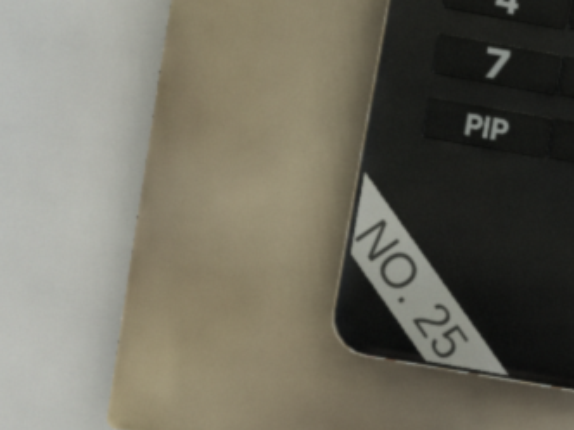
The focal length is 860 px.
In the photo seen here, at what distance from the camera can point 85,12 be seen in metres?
0.153

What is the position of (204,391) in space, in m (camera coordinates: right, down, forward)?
(-0.011, 0.025, 0.124)

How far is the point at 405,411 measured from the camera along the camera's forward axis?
0.121 metres

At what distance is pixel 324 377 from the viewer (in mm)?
122

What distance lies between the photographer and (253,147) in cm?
12.2

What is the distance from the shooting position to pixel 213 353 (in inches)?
4.87

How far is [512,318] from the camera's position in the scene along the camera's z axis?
0.312 feet

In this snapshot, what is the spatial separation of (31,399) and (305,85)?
77 mm

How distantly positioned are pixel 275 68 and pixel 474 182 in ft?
0.126

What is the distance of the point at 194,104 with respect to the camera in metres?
0.122

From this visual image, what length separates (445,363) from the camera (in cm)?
9.6

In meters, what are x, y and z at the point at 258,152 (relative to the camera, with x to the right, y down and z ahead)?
(-0.004, -0.009, 0.122)

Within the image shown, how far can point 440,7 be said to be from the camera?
9.5cm

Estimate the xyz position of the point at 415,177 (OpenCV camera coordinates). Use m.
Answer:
(0.015, -0.004, 0.096)
